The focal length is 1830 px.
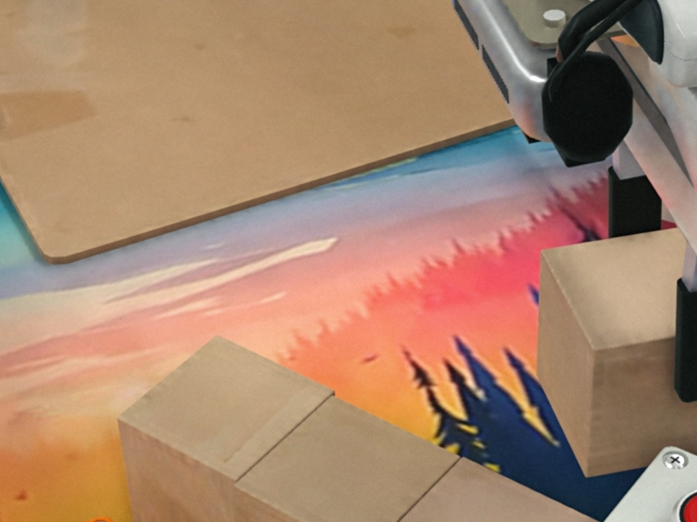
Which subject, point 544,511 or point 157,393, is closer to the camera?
point 544,511

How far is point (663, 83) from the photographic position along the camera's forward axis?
52.1cm

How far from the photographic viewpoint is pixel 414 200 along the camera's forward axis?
0.880 m

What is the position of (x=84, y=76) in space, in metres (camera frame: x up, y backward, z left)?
(0.098, -0.971, 0.141)

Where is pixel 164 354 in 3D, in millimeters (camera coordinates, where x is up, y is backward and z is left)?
(-41, -797, 80)

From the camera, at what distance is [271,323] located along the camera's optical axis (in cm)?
81.1

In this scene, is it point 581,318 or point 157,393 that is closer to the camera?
point 581,318

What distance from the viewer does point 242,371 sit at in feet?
2.287

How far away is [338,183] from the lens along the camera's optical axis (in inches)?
35.19

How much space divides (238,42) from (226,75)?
3.3 cm

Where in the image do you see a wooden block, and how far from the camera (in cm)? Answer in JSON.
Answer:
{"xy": [371, 468], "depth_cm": 65.3}

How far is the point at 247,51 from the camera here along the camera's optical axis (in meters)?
0.985

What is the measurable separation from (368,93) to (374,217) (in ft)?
0.332

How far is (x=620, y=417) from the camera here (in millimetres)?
626

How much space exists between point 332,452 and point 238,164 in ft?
0.893

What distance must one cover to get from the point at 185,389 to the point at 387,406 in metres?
0.109

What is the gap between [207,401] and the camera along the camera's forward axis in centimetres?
68.4

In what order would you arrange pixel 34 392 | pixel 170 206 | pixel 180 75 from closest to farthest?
pixel 34 392
pixel 170 206
pixel 180 75
